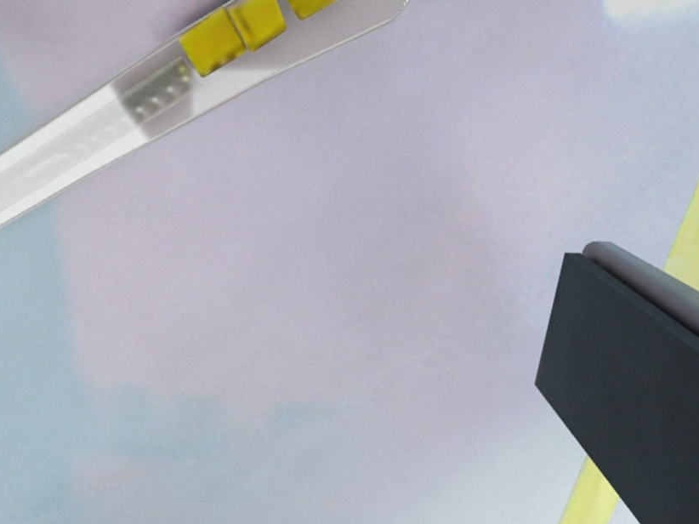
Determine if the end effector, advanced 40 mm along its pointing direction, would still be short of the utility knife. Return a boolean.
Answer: True
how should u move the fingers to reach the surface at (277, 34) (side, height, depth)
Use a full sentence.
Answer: Along the gripper's own axes, the surface at (277, 34) is offset from the fingertips by 4 mm right, 35 mm up and 80 mm forward.
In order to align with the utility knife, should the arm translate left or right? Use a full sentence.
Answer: In the photo, the utility knife is found to the left of the gripper.
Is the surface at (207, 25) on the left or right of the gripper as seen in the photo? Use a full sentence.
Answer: With respect to the fingers, the surface at (207, 25) is located on the left.
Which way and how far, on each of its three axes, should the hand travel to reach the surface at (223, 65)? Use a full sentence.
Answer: The TCP reaches the surface at (223, 65) after a tool-frame translation of 9 mm left, 28 mm up and 82 mm forward.
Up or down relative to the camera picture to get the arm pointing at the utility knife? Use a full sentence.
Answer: As shown by the wrist cam, the gripper reaches the utility knife in aim by moving up.
